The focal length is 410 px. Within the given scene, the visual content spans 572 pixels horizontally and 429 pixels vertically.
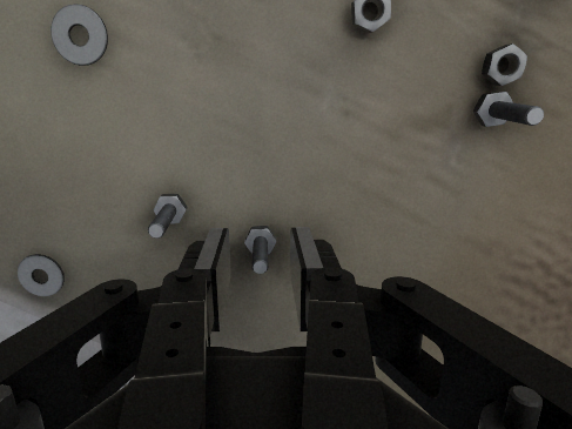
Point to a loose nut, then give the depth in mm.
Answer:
(359, 20), 142 mm

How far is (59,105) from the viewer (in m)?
0.150

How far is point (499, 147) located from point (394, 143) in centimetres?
4.0

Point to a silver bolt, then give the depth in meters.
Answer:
(174,205), 0.161 meters

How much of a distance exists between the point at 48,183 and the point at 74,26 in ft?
0.203

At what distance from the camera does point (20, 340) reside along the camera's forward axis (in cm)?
8.6

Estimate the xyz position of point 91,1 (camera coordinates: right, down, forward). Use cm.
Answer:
(-6.9, -7.5, 13.9)

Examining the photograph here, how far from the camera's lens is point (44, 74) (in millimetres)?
146

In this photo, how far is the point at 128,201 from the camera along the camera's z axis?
6.47 inches

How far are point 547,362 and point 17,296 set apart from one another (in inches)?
7.69

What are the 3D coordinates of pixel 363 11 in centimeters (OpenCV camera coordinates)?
(2.7, -7.1, 14.6)

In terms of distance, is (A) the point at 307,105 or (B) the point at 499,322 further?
(B) the point at 499,322

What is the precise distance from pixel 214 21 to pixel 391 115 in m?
0.074

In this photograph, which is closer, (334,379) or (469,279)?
(334,379)

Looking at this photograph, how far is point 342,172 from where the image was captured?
16.5 cm

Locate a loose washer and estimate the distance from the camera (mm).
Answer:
(88, 19), 139 mm

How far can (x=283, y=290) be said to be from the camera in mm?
182

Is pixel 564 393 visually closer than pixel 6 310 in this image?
Yes

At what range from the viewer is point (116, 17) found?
0.464 ft

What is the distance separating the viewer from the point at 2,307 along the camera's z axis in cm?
17.5
